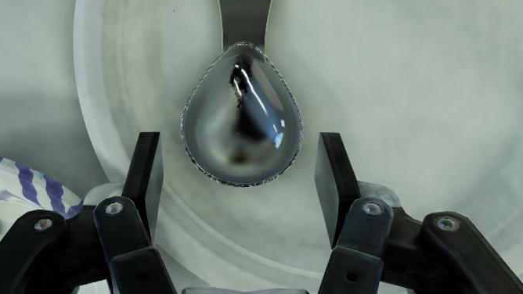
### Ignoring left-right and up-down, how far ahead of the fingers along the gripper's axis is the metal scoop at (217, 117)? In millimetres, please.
27mm

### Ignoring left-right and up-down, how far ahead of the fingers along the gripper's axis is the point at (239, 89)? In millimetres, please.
36mm

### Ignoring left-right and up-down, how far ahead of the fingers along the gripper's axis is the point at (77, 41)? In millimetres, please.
32mm

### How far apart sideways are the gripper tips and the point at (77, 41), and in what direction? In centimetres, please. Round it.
6cm to the left

